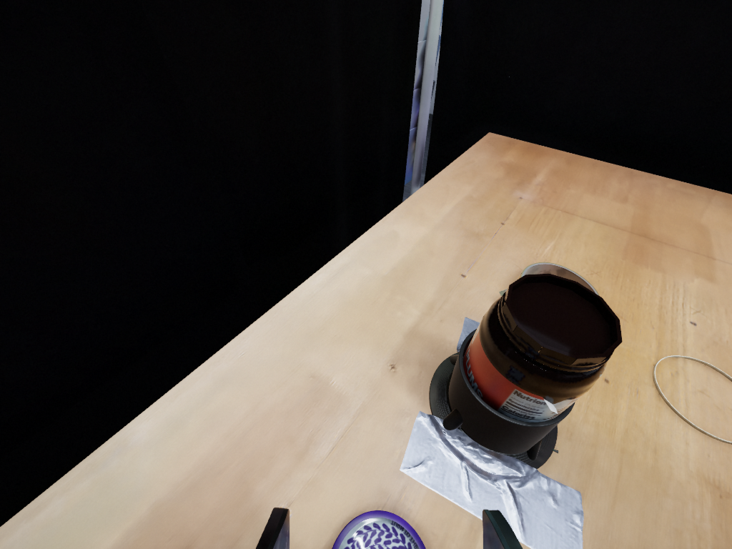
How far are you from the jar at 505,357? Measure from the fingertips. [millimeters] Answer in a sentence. The gap between the jaw tips and the jar at 505,357 is about 101 millimetres.
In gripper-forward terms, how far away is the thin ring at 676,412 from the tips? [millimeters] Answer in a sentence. In the gripper's forward direction, the gap from the tips to the thin ring at 676,412 measures 113 millimetres.
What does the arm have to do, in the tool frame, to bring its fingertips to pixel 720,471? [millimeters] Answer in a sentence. Measured from the fingertips in the gripper's own frame, pixel 720,471 lies 262 millimetres to the right, 31 millimetres down and 87 millimetres forward.
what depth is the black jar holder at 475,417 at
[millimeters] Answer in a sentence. The distance from the camera to the black jar holder at 475,417 is 215 millimetres.
